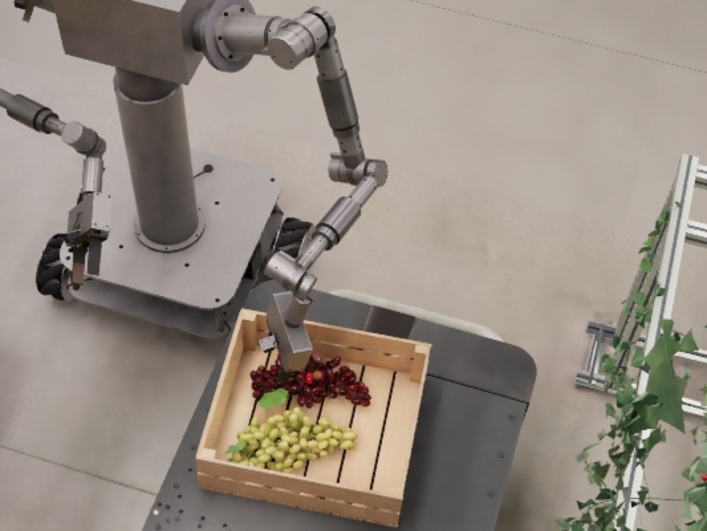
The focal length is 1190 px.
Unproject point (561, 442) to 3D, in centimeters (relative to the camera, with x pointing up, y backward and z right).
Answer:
(-47.6, -321.0, 56.0)

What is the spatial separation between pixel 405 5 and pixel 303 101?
0.577m

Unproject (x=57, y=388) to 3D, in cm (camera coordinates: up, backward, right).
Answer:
(-33.4, -325.4, -80.5)

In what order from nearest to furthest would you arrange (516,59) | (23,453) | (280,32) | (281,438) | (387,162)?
(280,32)
(281,438)
(23,453)
(387,162)
(516,59)

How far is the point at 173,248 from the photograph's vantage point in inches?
124.53

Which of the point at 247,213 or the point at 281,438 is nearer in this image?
the point at 281,438

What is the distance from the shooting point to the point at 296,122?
12.593ft

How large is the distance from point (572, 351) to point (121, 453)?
1.276 m

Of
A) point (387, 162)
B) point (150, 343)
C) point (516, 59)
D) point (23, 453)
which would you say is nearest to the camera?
point (23, 453)

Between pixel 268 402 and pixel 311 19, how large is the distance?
841 millimetres

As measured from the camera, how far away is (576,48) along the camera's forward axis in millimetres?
4077

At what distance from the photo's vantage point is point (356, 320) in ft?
9.356

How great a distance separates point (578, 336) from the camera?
3.406 metres

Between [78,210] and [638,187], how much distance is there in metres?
1.863

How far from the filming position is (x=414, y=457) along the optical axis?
8.692 feet

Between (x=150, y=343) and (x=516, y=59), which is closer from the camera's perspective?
(x=150, y=343)

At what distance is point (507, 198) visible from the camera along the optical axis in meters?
3.688

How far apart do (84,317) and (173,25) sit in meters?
1.185

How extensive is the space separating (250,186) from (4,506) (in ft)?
3.477

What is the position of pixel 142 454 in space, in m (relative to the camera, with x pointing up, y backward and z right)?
(-0.498, -3.149, -0.555)

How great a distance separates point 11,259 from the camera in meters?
3.494

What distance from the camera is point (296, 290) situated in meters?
2.399
